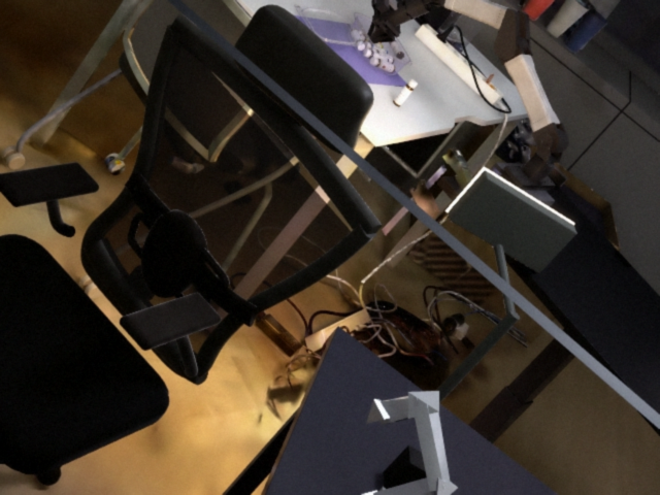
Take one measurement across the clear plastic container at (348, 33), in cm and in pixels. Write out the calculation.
True size ~ 32.3 cm
Edges: (305, 6), (411, 64)
Size in the image = sqrt((411 - 305)**2 + (64 - 6)**2) = 121 px
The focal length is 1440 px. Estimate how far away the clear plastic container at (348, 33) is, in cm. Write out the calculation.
Distance from the camera = focal length * true size / size in the image = 1440 * 32.3 / 121 = 384.4 cm
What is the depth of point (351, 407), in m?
2.517
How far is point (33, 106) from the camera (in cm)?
414.8
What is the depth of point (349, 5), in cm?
412.3
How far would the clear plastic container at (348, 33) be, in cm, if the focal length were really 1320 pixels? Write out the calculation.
Distance from the camera = focal length * true size / size in the image = 1320 * 32.3 / 121 = 352.4 cm
